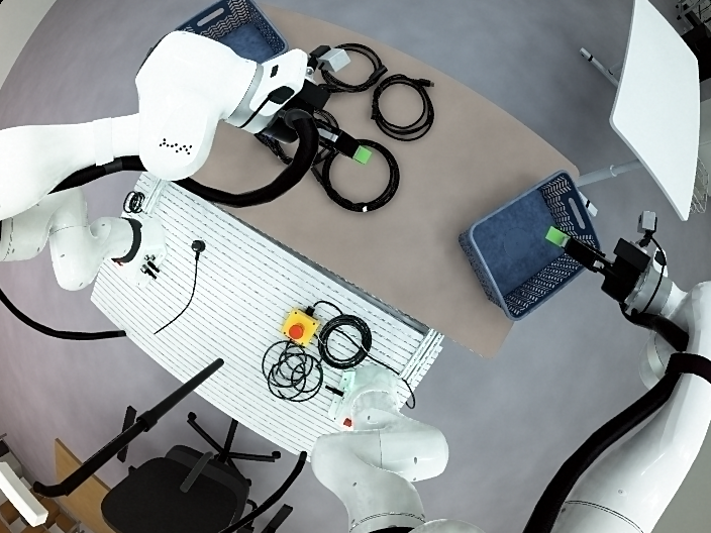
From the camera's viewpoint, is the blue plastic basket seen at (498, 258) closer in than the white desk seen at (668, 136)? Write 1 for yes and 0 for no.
1
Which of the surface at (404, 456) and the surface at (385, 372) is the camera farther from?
the surface at (385, 372)
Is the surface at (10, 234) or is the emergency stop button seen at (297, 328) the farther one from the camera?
the emergency stop button seen at (297, 328)
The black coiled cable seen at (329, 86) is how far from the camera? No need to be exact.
about 65 centimeters
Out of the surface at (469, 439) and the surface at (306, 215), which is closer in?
the surface at (306, 215)
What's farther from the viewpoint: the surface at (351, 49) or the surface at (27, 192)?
the surface at (351, 49)
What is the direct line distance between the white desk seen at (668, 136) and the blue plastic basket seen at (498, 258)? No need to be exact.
about 124 centimeters
